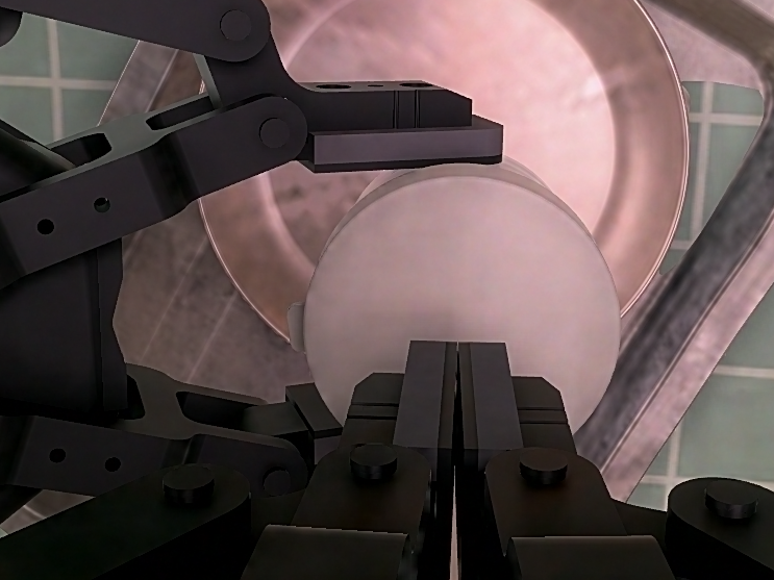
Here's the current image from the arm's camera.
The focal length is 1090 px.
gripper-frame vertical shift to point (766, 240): Down by 1.5 centimeters.
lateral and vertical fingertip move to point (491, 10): Right by 1.0 centimeters, up by 4.8 centimeters.
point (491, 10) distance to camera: 30.6 centimeters.
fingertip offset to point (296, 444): Left by 2.9 centimeters, down by 2.5 centimeters, forward by 4.5 centimeters.
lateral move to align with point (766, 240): Right by 8.7 centimeters.
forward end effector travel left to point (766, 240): 15.5 centimeters.
